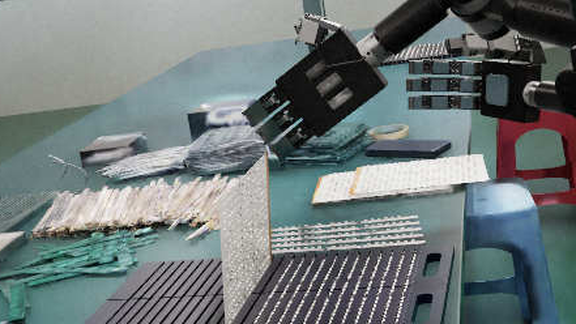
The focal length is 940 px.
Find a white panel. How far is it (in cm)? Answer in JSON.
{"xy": [463, 173], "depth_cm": 159.5}
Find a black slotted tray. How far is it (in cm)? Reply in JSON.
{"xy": [436, 295], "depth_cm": 111.4}
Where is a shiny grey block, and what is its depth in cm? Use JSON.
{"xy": [123, 146], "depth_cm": 217.3}
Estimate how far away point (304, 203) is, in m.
1.626
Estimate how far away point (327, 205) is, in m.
1.589
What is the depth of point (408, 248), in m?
1.285
